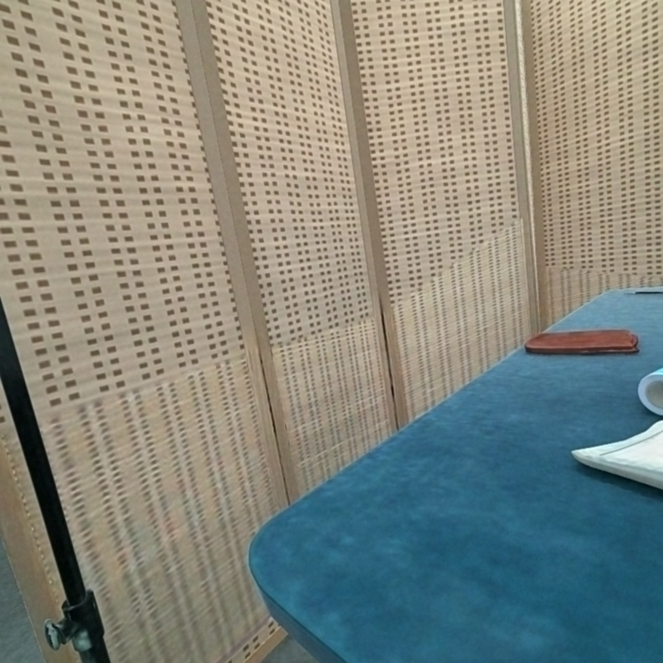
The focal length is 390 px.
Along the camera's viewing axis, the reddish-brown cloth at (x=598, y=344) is 66.5 centimetres out.
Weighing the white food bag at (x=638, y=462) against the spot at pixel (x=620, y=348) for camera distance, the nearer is the white food bag at (x=638, y=462).
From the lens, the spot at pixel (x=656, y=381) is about 43.0 centimetres away.
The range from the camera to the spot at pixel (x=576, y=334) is 74.4 centimetres.
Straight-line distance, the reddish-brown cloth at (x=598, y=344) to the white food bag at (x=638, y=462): 39.9 centimetres.
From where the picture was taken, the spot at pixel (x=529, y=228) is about 115.2 centimetres away.
